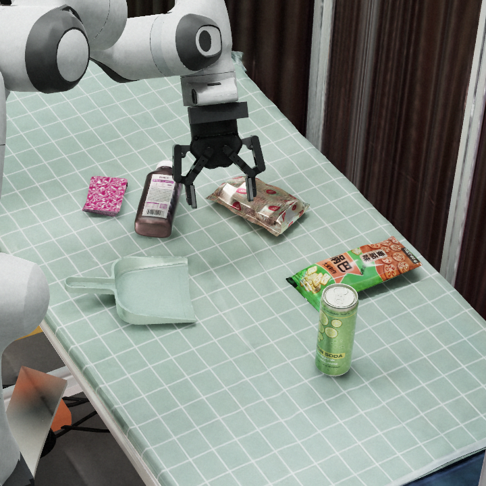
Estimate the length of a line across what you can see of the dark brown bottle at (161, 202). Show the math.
True size ≈ 6.4 cm
Edges: (141, 197), (178, 206)
Size in the image = √((178 - 141)² + (206 - 197)²) = 38 px
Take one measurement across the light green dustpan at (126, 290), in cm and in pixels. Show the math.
True size ≈ 19.2 cm
Edges: (72, 293), (188, 288)
Size in the image = √((188 - 72)² + (293 - 288)²) = 116 px
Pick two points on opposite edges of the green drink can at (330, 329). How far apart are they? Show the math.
True size ≈ 5.6 cm
Edges: (317, 328), (354, 331)
Size in the image = √((354 - 317)² + (331 - 328)²) = 37 px
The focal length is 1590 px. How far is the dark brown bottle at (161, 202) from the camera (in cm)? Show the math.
Depth = focal length × true size / size in the image = 1590 × 6.4 / 38 = 267.8 cm
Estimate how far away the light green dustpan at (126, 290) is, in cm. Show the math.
Depth = focal length × true size / size in the image = 1590 × 19.2 / 116 = 263.2 cm
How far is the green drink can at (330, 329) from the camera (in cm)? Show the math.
Depth = focal length × true size / size in the image = 1590 × 5.6 / 37 = 240.6 cm
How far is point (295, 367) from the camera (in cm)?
243.9
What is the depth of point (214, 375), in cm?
241.8
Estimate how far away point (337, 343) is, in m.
2.377
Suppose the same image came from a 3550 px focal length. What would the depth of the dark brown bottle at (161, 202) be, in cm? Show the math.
Depth = focal length × true size / size in the image = 3550 × 6.4 / 38 = 597.9 cm
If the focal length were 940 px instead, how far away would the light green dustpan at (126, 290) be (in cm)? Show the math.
Depth = focal length × true size / size in the image = 940 × 19.2 / 116 = 155.6 cm
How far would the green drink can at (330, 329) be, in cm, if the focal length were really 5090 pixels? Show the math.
Depth = focal length × true size / size in the image = 5090 × 5.6 / 37 = 770.4 cm
